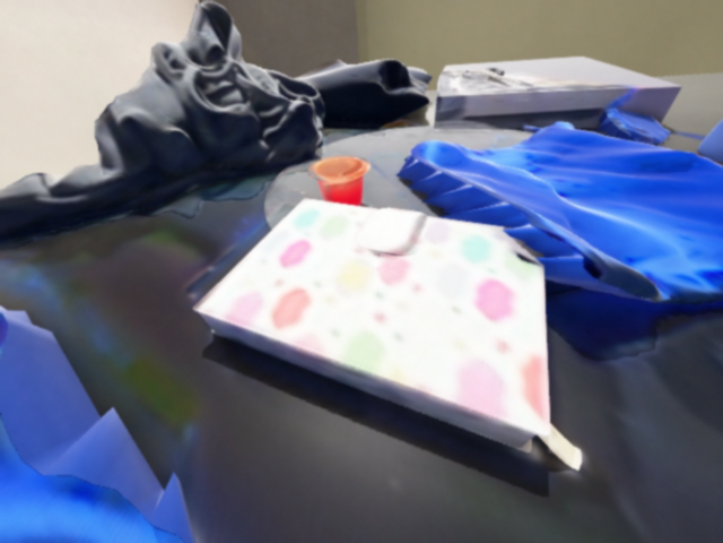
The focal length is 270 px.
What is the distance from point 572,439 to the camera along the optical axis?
98 mm

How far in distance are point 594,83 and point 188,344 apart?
0.511 metres

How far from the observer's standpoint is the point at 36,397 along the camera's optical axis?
0.090 m

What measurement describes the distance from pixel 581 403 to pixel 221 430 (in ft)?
0.466

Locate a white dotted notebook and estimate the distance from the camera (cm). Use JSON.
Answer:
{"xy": [364, 290], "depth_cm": 13.1}

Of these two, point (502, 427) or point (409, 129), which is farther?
point (409, 129)

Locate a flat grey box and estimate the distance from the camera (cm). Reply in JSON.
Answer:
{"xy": [595, 93], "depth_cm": 31.6}

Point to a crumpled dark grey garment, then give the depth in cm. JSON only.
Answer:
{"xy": [172, 122], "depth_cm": 27.0}

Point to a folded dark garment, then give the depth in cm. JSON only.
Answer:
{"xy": [348, 105], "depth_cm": 41.2}

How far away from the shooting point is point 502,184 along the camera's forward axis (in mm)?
195

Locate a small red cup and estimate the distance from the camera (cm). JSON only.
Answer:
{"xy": [329, 173], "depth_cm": 23.4}

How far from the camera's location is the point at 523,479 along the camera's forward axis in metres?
0.091

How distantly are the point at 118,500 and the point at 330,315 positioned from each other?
8.0 centimetres

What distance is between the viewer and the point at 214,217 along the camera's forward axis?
0.806ft

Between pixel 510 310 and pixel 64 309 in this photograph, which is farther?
pixel 64 309

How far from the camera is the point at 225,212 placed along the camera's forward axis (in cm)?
25.2

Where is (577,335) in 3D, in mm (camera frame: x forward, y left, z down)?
(129, -102, 30)

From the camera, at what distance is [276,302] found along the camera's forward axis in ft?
0.428

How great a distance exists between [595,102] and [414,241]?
1.145ft

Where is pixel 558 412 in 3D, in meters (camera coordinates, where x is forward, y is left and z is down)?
(0.105, -0.075, 0.054)

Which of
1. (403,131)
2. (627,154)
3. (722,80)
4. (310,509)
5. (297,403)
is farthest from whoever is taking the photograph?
(722,80)

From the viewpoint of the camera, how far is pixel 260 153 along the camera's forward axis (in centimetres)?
30.3
